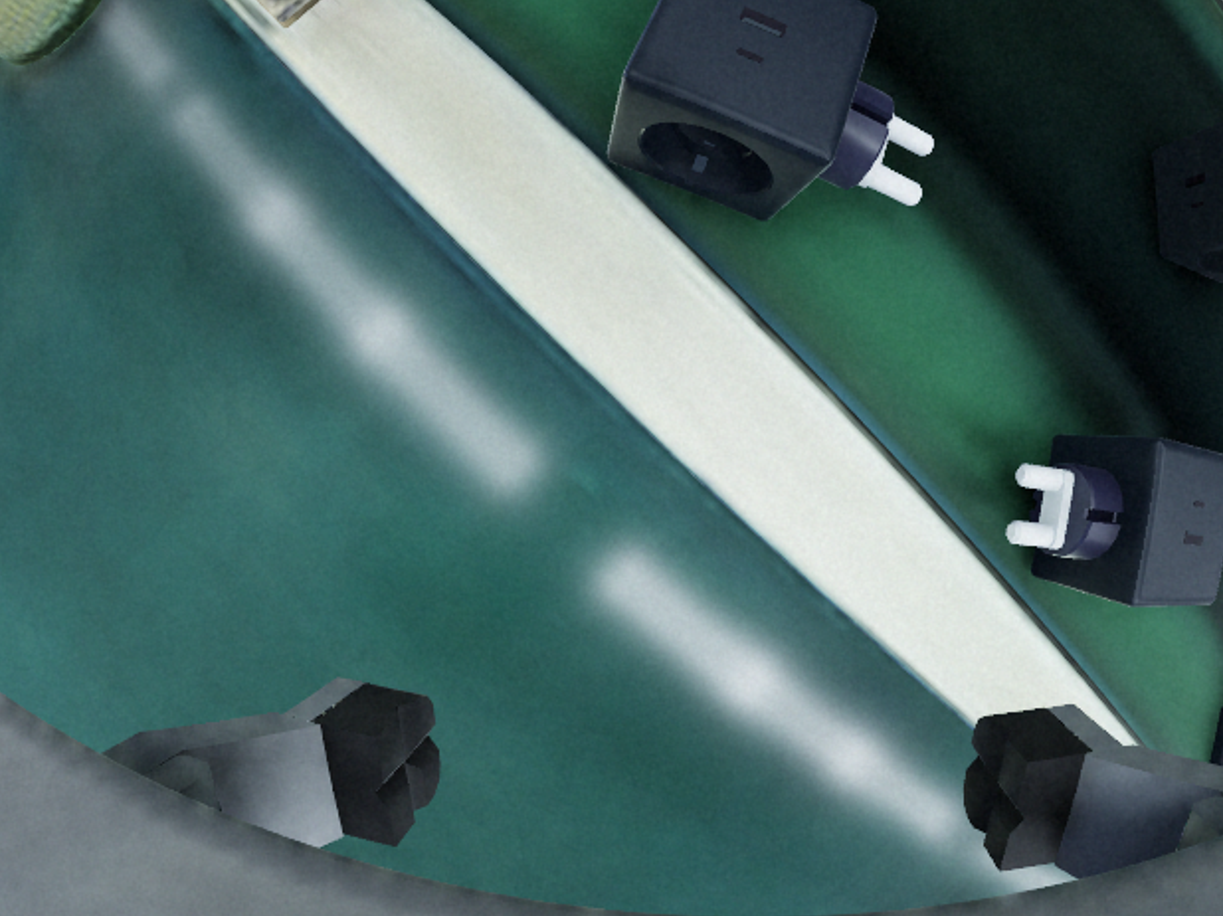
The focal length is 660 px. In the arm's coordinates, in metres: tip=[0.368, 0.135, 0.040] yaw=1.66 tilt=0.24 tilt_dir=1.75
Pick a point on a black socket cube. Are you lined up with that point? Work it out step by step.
Black socket cube: pixel (727, 34)
Where the gripper would land: (621, 571)
Offset right in the picture ≈ 0.014 m
Offset up in the picture ≈ 0.145 m
Picture right, in the arm's axes = (cos(yaw), sin(yaw)) = (cos(1.66), sin(1.66)) = (-0.089, 0.996)
Picture up, in the arm's axes = (-sin(yaw), cos(yaw)) = (-0.996, -0.089)
Move = offset right × picture right + offset up × picture up = 0.014 × (-0.089, 0.996) + 0.145 × (-0.996, -0.089) = (-0.146, 0.001) m
Goal = tip + move = (0.368, 0.135) + (-0.146, 0.001) = (0.222, 0.136) m
Length of the move = √((-0.146)² + 0.001²) = 0.146 m
Lined up (within 0.02 m)? 0.146 ≥ 0.02, so no
